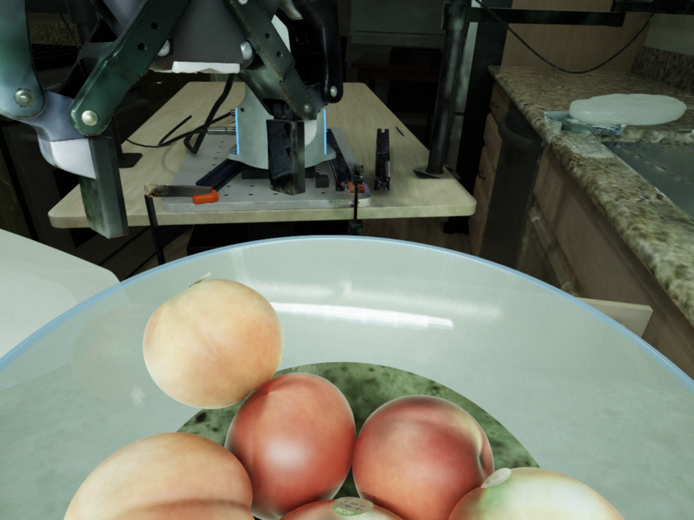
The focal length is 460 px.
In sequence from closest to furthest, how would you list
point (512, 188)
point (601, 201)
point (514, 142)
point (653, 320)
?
1. point (653, 320)
2. point (601, 201)
3. point (514, 142)
4. point (512, 188)

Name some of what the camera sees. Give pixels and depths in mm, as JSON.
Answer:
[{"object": "round fruit", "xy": [237, 347], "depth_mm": 208}]

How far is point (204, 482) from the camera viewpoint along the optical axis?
0.513 feet

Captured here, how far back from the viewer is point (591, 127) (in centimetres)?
99.4

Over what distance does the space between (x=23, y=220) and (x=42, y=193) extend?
110 millimetres

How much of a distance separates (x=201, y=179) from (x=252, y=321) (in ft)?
1.810

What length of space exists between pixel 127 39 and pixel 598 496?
0.220 metres

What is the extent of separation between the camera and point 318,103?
235 mm

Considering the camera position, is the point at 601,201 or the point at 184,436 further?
the point at 601,201

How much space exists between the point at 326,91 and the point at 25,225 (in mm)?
1698

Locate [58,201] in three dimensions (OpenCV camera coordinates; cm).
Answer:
(-101.7, -20.7, 161.1)

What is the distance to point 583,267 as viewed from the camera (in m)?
0.786

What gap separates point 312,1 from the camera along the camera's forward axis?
209 millimetres

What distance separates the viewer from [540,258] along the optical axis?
105.5 cm

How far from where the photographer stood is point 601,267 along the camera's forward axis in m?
0.716

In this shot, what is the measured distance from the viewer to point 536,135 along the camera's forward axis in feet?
4.029

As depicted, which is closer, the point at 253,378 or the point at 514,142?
the point at 253,378

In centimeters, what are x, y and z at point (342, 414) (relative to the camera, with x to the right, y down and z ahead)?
(-0.2, 7.2, 21.2)
